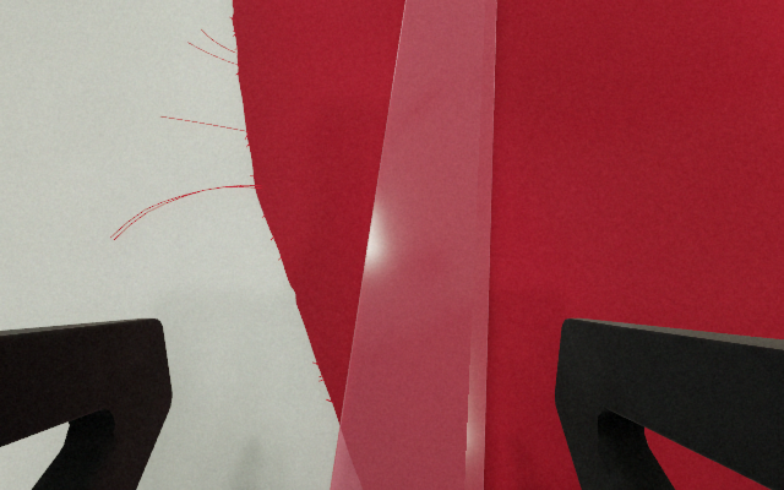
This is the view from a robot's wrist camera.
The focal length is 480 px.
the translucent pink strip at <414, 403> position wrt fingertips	Right 1.0cm / down 3.2cm / forward 3.7cm
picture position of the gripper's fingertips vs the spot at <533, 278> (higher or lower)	Lower
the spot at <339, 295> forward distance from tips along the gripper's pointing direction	5.9cm
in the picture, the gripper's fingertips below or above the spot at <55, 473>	Above
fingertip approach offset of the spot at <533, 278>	6.2cm
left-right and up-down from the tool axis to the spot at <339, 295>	Left 1.0cm / down 1.3cm
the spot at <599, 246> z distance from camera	13.9cm
